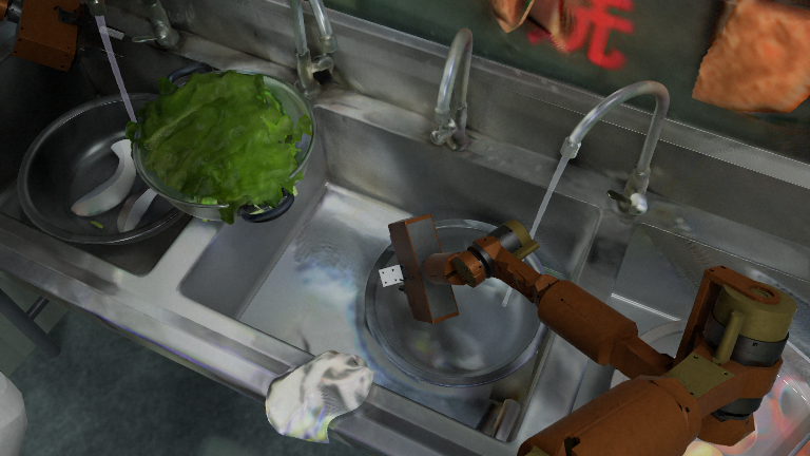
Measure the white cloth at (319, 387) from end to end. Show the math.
Real span ≈ 13.6 cm
Opposite edges: (281, 433), (349, 353)
Span in pixels = √((349 − 281)² + (433 − 353)²) = 105 px
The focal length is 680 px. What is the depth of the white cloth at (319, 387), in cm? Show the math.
Depth = focal length × real span ÷ span in pixels = 680 × 13.6 ÷ 105 = 88.1 cm
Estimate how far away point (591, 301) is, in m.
0.737
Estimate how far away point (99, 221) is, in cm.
131.2
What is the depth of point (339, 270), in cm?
125.7
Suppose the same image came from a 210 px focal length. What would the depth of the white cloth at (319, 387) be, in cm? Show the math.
Depth = focal length × real span ÷ span in pixels = 210 × 13.6 ÷ 105 = 27.2 cm
